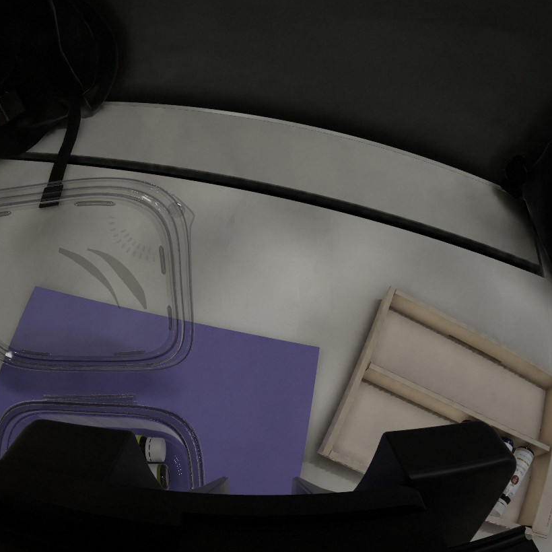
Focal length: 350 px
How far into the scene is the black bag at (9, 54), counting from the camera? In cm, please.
31.7 cm.
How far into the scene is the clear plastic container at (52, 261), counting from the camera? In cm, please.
19.1 cm.
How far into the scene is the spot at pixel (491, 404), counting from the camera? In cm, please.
31.4 cm.
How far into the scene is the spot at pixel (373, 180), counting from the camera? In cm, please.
46.4 cm.
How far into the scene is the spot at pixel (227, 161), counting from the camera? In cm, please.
45.9 cm.
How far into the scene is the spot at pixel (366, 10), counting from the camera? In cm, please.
36.1 cm.
